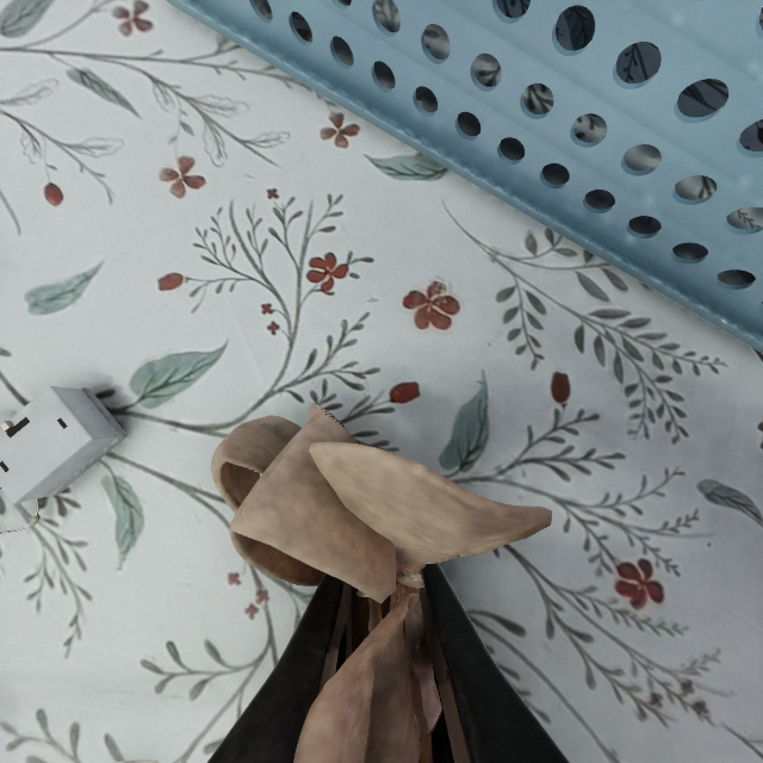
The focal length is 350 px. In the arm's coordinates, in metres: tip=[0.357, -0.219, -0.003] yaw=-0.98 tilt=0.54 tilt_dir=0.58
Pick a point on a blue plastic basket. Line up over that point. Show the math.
Blue plastic basket: pixel (651, 109)
Going straight down, the gripper lands at: (383, 566)
Error right in the image: about 0.058 m
Error up in the image: about 0.112 m
Image right, in the arm's axes = (cos(yaw), sin(yaw)) = (cos(-0.98), sin(-0.98)) = (0.557, -0.830)
Image up, in the arm's axes = (-sin(yaw), cos(yaw)) = (0.830, 0.557)
Move = error right * image right + error up * image up = 0.058 * (0.557, -0.830) + 0.112 * (0.830, 0.557) = (0.125, 0.014) m
New position = tip + move = (0.357, -0.219) + (0.125, 0.014) = (0.482, -0.205) m
Length of the move = sqrt(0.125^2 + 0.014^2) = 0.126 m
Lined up before moving (within 0.02 m)? 0.126 >= 0.02, so no
